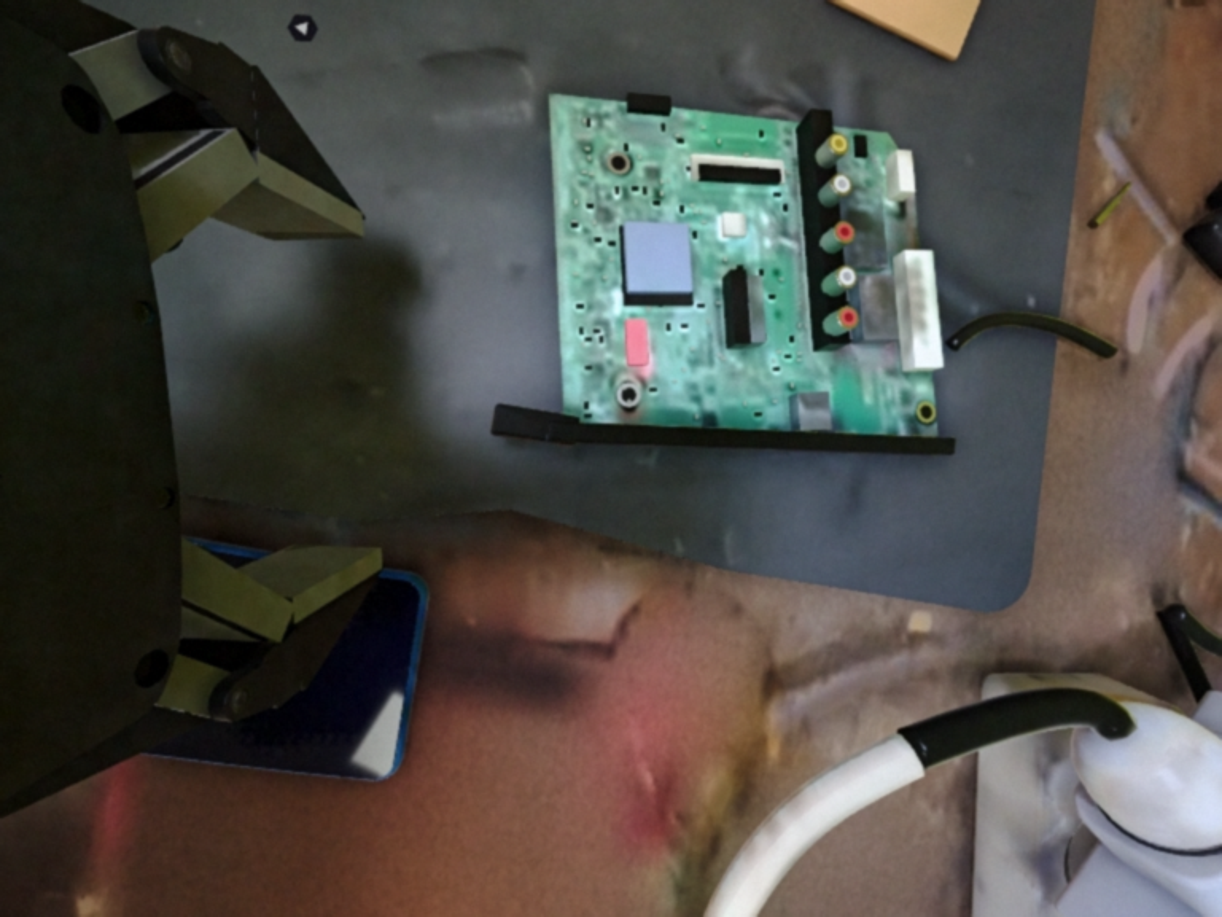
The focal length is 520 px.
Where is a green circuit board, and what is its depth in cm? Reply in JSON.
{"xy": [729, 250], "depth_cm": 19.5}
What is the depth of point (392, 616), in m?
0.19
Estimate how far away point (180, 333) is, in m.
0.19
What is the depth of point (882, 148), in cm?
21.0
